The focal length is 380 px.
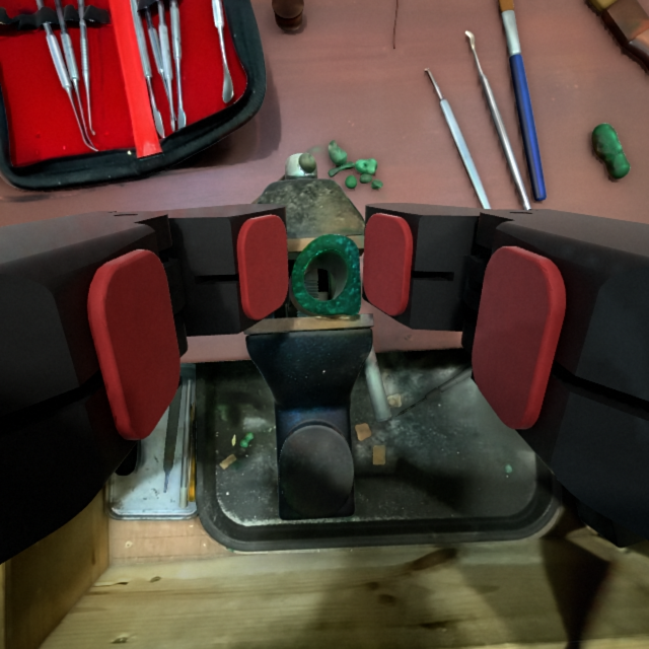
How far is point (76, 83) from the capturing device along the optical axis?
0.278 metres

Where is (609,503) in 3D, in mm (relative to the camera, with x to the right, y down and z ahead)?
(45, 29, 60)

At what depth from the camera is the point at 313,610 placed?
36.3 cm

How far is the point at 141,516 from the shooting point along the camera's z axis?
0.449 m

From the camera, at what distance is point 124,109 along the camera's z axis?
0.925 ft

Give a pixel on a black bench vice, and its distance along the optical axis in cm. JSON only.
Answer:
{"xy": [296, 358], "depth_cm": 17.7}

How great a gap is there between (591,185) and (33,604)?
1.927 ft

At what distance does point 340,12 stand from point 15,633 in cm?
56.9

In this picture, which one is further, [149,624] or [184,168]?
[149,624]

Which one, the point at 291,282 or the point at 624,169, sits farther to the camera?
the point at 624,169

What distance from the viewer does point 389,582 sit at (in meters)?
0.399

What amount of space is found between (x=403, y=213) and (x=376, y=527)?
0.440 meters

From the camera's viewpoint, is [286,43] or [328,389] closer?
[328,389]

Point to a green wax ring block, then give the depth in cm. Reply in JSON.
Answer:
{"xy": [338, 254], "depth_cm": 15.2}

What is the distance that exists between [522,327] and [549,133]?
30.3 centimetres

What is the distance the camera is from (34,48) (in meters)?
0.283

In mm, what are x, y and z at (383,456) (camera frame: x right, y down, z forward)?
(72, 161, 459)

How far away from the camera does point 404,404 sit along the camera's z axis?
46.4 centimetres

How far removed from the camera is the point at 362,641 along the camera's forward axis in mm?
324
